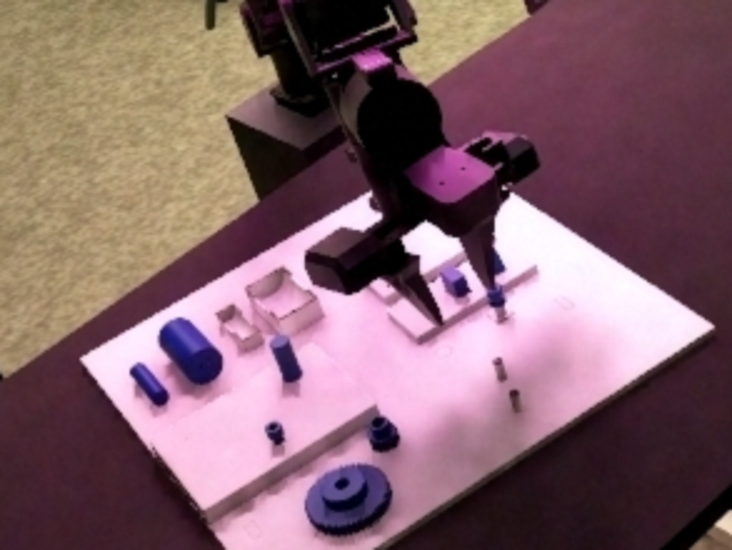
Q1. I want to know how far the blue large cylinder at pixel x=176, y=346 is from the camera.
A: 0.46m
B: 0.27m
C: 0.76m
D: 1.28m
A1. D

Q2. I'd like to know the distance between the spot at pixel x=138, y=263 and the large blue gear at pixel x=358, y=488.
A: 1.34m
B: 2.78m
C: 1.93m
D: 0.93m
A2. C

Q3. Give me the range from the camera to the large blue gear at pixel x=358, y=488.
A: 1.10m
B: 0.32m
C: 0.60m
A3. A

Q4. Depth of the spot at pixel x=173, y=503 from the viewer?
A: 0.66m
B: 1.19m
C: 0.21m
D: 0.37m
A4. B

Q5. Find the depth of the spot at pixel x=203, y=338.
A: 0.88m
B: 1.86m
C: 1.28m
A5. C

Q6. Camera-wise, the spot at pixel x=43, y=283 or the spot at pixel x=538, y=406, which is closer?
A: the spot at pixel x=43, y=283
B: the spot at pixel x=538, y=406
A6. B

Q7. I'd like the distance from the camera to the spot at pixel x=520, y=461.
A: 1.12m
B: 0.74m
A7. A

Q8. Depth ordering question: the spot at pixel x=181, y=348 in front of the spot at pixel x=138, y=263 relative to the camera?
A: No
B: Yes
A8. B

